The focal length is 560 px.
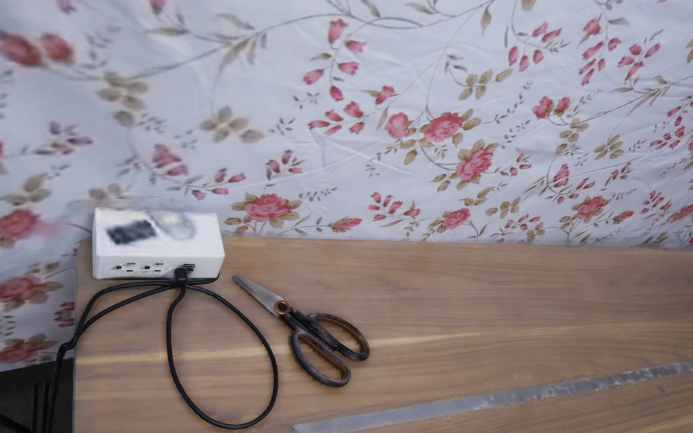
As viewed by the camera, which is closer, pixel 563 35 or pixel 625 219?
pixel 563 35

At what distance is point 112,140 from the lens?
1.918ft

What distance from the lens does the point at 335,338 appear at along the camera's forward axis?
0.683 meters

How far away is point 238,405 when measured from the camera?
0.594 m

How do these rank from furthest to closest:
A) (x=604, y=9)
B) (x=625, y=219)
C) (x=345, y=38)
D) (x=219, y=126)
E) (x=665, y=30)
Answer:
(x=625, y=219) > (x=665, y=30) > (x=604, y=9) > (x=219, y=126) > (x=345, y=38)

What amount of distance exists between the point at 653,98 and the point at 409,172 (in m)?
0.382

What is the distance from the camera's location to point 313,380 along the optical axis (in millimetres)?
648

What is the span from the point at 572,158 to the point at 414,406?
1.492ft

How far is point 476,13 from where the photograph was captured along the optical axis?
58.3cm

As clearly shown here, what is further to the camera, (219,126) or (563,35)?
(563,35)

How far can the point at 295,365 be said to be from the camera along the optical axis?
0.652 m

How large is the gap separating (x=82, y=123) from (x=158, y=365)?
25.9 cm

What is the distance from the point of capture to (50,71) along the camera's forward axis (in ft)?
1.642

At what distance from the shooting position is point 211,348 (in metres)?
0.626

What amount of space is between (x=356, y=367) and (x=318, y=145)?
27.4cm

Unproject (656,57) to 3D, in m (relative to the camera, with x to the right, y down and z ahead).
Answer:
(0.409, -0.210, 0.740)

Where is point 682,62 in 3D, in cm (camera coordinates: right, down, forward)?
(46.3, -21.1, 77.0)
